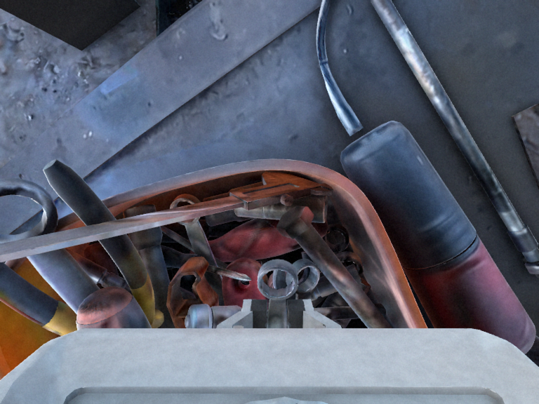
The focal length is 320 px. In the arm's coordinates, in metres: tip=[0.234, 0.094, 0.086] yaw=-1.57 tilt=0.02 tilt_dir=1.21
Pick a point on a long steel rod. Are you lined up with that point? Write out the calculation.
Long steel rod: pixel (417, 57)
Where the gripper would land: (276, 293)
Error right in the picture ≈ 0.111 m
Error up in the picture ≈ 0.171 m
Picture right, in the arm's axes = (cos(yaw), sin(yaw)) = (cos(-1.57), sin(-1.57)) = (0.001, -1.000)
Picture up, in the arm's axes = (-sin(yaw), cos(yaw)) = (1.000, 0.001)
Move = error right * picture right + error up * picture up = 0.111 * (0.001, -1.000) + 0.171 * (1.000, 0.001) = (0.171, -0.111) m
New position = tip + move = (0.234, 0.094) + (0.171, -0.111) = (0.405, -0.017) m
Distance to move = sqrt(0.171^2 + (-0.111)^2) = 0.204 m
Lined up (within 0.02 m)? 0.204 >= 0.02, so no
